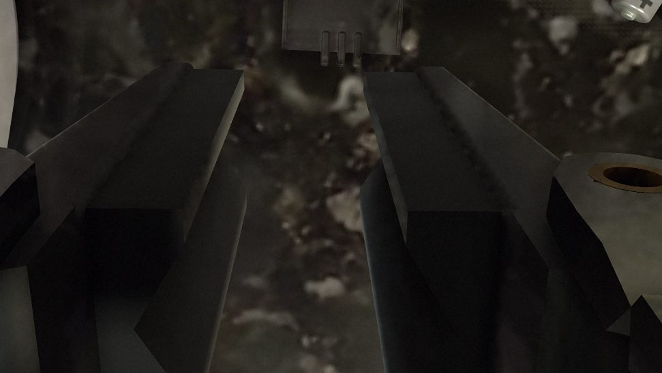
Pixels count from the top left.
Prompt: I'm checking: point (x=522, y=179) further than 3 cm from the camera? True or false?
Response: true

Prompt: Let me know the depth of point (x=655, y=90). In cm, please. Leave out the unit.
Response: 18.5

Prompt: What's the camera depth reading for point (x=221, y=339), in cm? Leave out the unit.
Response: 19.6

